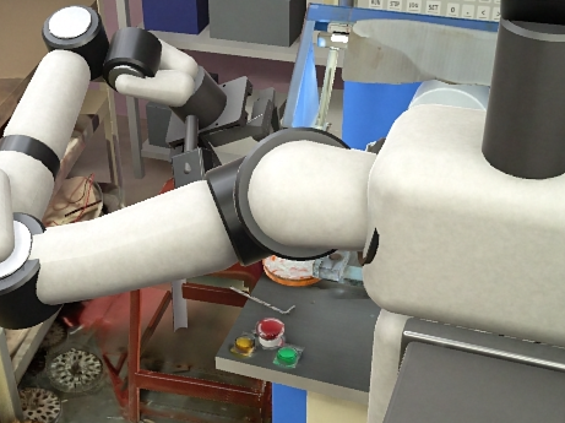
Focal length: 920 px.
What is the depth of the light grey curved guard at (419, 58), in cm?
134.9
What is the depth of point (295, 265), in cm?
139.4
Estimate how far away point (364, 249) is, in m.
0.653
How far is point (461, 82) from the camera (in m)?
1.281
